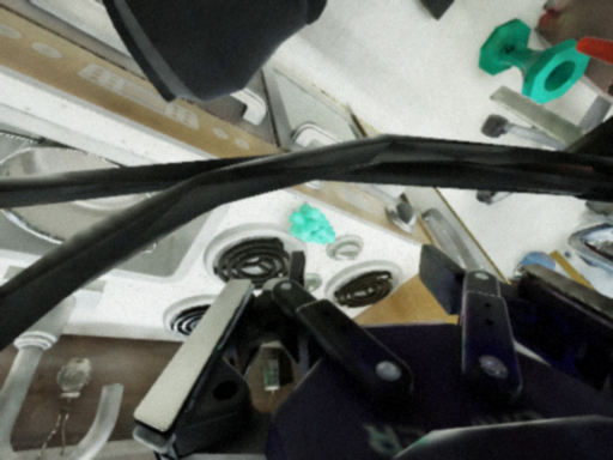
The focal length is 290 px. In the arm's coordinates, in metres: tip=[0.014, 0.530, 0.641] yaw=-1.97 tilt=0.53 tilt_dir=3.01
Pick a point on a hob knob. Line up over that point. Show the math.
Hob knob: pixel (341, 252)
Where the gripper would land: (260, 2)
Gap right in the image: about 0.036 m
Gap up in the image: about -0.172 m
Image right, in the arm's axes = (cos(yaw), sin(yaw)) = (cos(-1.97), sin(-1.97)) = (-0.389, -0.921)
Image up, in the arm's axes = (-sin(yaw), cos(yaw)) = (0.921, -0.389)
Move = gap right * image right + gap up * image up = 0.036 * (-0.389, -0.921) + (-0.172) * (0.921, -0.389) = (-0.172, 0.034) m
Target = tip + move = (0.014, 0.530) + (-0.172, 0.034) = (-0.158, 0.564) m
Distance to move = sqrt((-0.172)^2 + 0.034^2) = 0.175 m
Lined up already (within 0.02 m)? 0.175 >= 0.02, so no
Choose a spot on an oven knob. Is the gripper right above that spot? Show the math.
Oven knob: pixel (407, 215)
Where the gripper would land: (260, 2)
Gap right in the image: about 0.158 m
Gap up in the image: about -0.185 m
Image right, in the arm's axes = (cos(yaw), sin(yaw)) = (cos(-1.97), sin(-1.97)) = (-0.389, -0.921)
Image up, in the arm's axes = (-sin(yaw), cos(yaw)) = (0.921, -0.389)
Move = gap right * image right + gap up * image up = 0.158 * (-0.389, -0.921) + (-0.185) * (0.921, -0.389) = (-0.232, -0.074) m
Target = tip + move = (0.014, 0.530) + (-0.232, -0.074) = (-0.218, 0.456) m
Distance to move = sqrt((-0.232)^2 + (-0.074)^2) = 0.244 m
Lined up (within 0.02 m)? 0.244 >= 0.02, so no
